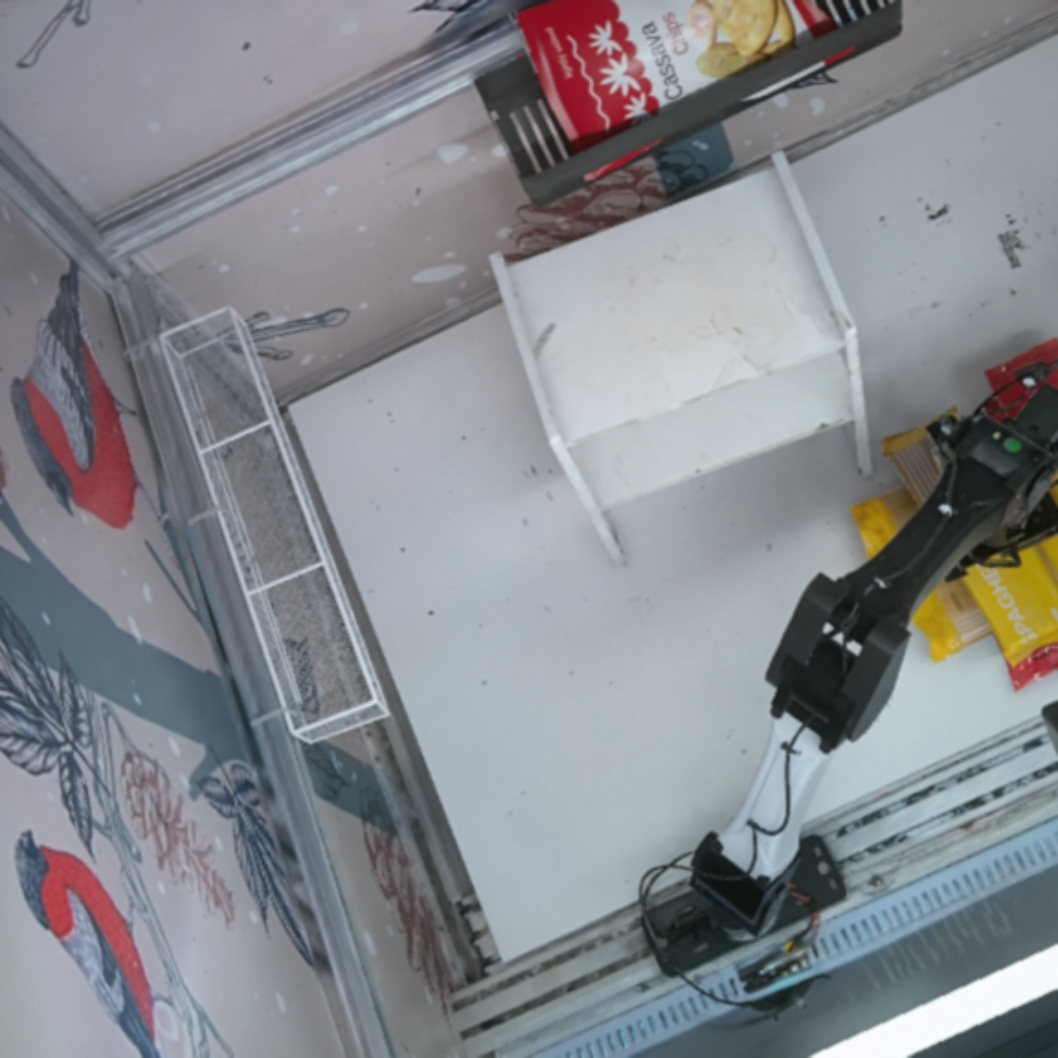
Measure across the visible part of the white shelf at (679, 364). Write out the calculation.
Real span ~ 29.1 cm
Opposite edges: (540, 414), (846, 305)
Span in the image = sqrt((846 - 540)**2 + (414 - 305)**2) = 325 px
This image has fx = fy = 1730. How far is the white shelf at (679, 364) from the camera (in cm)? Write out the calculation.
Depth = focal length * real span / span in the image = 1730 * 29.1 / 325 = 154.9 cm
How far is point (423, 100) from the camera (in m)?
1.660
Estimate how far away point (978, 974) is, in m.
1.676
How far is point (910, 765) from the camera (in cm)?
175.2
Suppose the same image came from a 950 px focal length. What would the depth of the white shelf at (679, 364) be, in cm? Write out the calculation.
Depth = focal length * real span / span in the image = 950 * 29.1 / 325 = 85.1 cm
